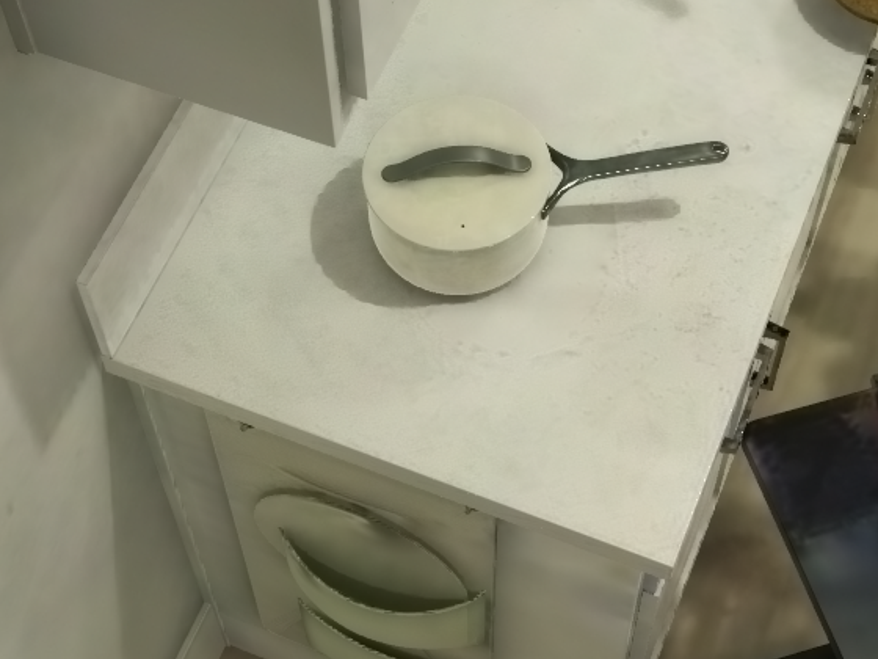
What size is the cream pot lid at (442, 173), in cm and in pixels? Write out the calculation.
Real span ≈ 20.1 cm
Endpoints: (362, 173), (551, 173)
Apparent span = 551 - 362 = 189 px
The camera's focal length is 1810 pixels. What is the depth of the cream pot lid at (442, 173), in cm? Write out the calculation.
Depth = focal length * real span / apparent span = 1810 * 20.1 / 189 = 192.5 cm
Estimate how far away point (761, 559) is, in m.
2.81
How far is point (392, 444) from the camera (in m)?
1.90
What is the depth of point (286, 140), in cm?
211.3
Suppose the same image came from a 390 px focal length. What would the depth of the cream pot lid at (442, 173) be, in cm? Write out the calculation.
Depth = focal length * real span / apparent span = 390 * 20.1 / 189 = 41.5 cm
